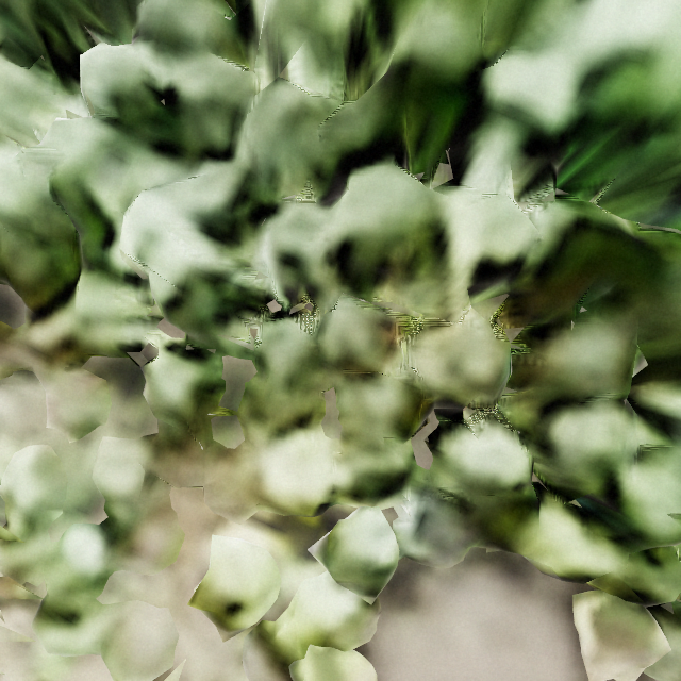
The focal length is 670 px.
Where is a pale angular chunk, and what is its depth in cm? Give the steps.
Pixel: (609, 642)
Edge pixels: (580, 643), (658, 625)
Size in pixels = √((658 - 580)² + (643 - 625)²) = 80 px
Physical size ≈ 1.1 cm
Distance from the camera = focal length · physical size / size in pixels = 670 · 1.1 / 80 = 9.2 cm
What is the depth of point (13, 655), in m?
0.106
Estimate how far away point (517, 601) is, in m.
0.106
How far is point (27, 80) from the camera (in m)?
0.093
